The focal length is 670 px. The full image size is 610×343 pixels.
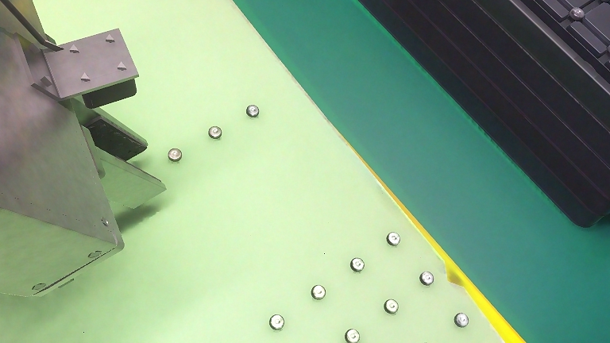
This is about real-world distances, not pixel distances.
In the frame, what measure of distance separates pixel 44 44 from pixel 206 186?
154mm

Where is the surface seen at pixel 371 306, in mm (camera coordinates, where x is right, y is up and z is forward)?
(40, -81, 404)

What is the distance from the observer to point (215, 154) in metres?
0.433

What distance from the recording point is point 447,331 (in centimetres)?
40.6

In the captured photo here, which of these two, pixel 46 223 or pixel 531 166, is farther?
pixel 531 166

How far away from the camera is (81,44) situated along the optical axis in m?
0.298

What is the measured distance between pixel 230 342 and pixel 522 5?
263mm

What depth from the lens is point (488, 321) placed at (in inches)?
16.29

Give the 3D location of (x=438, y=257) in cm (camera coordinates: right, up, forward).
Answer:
(8.5, -5.5, 42.9)

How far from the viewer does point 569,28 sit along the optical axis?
41.6 centimetres

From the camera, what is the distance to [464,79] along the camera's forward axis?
0.474 m

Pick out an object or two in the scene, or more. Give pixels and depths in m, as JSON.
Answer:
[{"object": "tray", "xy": [492, 66], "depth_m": 0.446}]

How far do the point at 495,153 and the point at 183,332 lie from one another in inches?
9.90

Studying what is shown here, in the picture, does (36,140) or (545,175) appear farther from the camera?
(545,175)

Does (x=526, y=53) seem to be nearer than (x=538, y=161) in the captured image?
Yes

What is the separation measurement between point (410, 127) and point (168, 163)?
17.1 centimetres

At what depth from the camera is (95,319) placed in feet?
1.209

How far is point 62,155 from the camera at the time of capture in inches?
10.35
